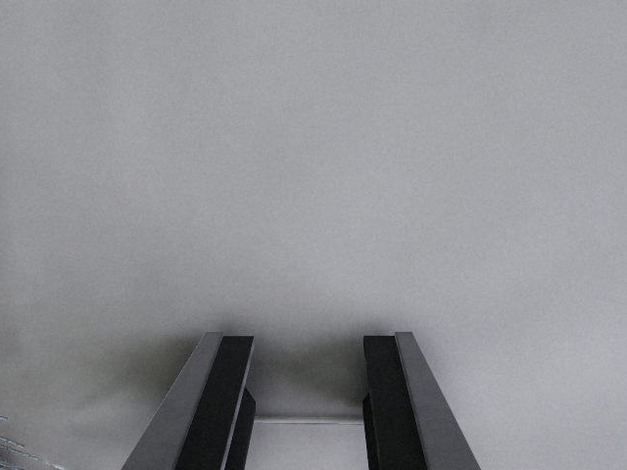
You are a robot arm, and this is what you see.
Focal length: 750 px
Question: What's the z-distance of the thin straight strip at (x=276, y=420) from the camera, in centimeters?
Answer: 18.5

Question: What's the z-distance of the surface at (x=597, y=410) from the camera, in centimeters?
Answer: 18.6

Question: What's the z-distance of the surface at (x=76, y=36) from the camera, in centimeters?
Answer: 19.0

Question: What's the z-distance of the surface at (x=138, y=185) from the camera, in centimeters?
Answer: 18.9

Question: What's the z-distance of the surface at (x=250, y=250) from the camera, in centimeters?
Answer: 18.8

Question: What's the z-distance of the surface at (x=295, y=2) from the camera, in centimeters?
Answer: 18.9

